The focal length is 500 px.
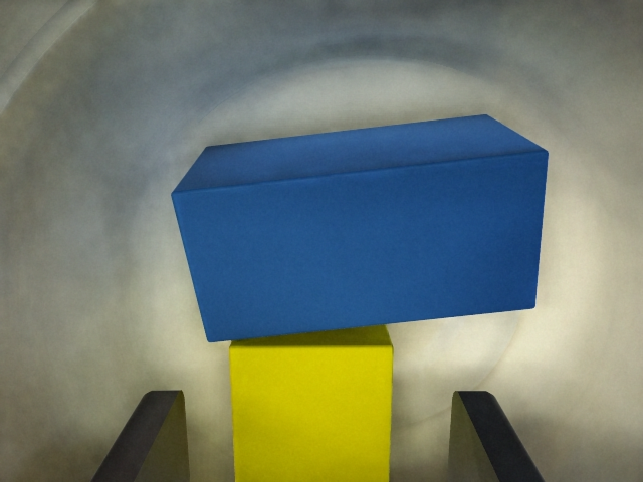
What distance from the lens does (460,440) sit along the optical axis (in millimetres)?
82

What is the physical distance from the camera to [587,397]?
0.368 feet

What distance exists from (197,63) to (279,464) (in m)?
0.08

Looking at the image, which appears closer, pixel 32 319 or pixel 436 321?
pixel 32 319

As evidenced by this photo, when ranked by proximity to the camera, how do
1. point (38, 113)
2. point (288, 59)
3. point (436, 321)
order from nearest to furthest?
1. point (38, 113)
2. point (288, 59)
3. point (436, 321)

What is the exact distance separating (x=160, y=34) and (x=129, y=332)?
2.52 inches

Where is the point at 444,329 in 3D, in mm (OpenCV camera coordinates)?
(30, 21, 120)

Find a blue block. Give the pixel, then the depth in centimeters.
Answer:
(318, 221), 8.1 centimeters

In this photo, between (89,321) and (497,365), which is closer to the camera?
(89,321)

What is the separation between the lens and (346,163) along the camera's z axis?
8.3 cm

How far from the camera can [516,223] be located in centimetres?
8.2

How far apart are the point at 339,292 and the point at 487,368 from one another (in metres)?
0.06

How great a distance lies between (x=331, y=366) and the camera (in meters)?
0.09

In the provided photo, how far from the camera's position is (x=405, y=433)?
0.416 ft

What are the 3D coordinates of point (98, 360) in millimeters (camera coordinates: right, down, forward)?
(-47, 25, 105)

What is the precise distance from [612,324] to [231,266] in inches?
3.29

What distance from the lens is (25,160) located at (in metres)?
0.08

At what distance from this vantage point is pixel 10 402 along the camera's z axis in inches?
3.51
